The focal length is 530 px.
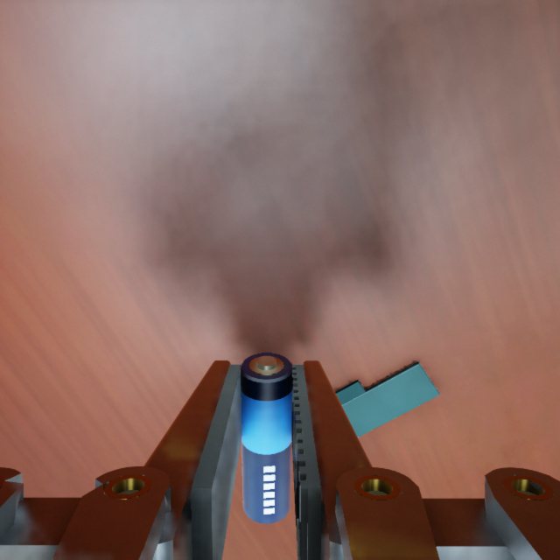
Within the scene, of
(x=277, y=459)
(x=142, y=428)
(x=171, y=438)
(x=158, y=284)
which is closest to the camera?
(x=171, y=438)

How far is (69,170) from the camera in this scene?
0.155 metres

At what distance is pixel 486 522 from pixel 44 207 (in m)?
0.144

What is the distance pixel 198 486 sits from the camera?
79mm

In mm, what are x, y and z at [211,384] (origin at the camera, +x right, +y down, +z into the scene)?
(-16, 24, 121)

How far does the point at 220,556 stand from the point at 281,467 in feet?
0.175

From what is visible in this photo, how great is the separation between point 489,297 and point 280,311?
2.67 inches

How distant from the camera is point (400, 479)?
0.070 m

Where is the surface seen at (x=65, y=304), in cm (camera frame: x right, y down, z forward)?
(-7.0, 0.8, 17.2)

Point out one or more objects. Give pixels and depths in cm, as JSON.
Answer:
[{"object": "blue battery", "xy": [259, 419], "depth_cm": 13.5}]

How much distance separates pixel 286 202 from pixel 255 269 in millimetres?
24

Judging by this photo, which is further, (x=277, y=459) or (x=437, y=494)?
(x=437, y=494)

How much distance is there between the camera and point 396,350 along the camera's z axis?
17.9 cm

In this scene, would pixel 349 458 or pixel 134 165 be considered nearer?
pixel 349 458

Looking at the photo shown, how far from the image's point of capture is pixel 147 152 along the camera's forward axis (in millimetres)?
153

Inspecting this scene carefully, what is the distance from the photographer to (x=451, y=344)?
0.178 m

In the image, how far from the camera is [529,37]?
141 mm

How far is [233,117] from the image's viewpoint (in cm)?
14.9
